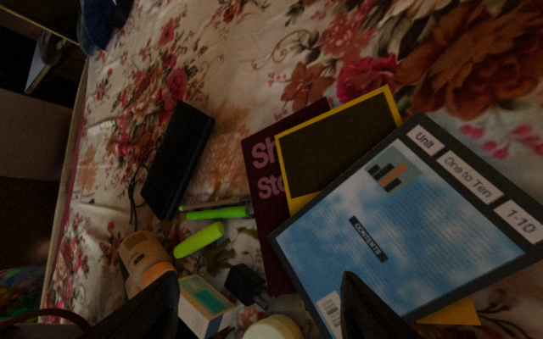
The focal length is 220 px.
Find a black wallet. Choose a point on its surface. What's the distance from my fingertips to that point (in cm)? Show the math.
Where the fingertips would meet: pixel (257, 284), depth ≈ 9.3 cm
Black wallet: pixel (180, 136), depth ≈ 36.7 cm
Ahead = object depth − fingertip depth = 36.7 − 9.3 = 27.4 cm
Right of the fingertips ≈ -14.3 cm
Down from the fingertips ≈ -10.1 cm
Distance = √(ahead² + right² + down²) = √(27.4² + (-14.3)² + (-10.1)²) = 32.5 cm
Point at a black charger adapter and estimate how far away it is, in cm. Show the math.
Position in the image: (238, 280)
Edge pixels: (228, 273), (268, 302)
Size in the image = √((268 − 228)² + (302 − 273)²) = 49 px
Physical size ≈ 5.8 cm
Depth = focal length × physical size ÷ size in the image = 220 × 5.8 ÷ 49 = 26.0 cm
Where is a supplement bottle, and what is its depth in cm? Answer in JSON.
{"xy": [139, 245], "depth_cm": 35.4}
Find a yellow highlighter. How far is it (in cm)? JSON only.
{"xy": [182, 252], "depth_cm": 33.8}
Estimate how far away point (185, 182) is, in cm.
36.6
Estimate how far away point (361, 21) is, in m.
0.260
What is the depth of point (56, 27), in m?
0.799
